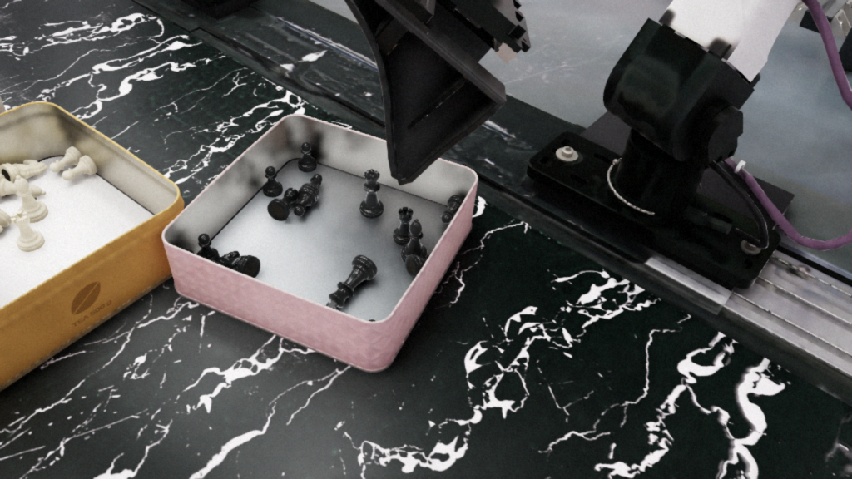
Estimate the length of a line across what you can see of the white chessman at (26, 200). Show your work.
Actual size ≈ 3.3 cm
Endpoints: (14, 184), (41, 220)
Apparent size = √((41 − 14)² + (220 − 184)²) = 45 px
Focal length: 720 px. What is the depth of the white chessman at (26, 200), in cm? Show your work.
Depth = focal length × actual size / apparent size = 720 × 3.3 / 45 = 52.8 cm
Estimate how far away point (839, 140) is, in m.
0.693
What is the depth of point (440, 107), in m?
0.357
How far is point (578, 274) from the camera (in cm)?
54.1
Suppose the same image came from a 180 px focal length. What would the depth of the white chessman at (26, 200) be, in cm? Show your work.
Depth = focal length × actual size / apparent size = 180 × 3.3 / 45 = 13.2 cm
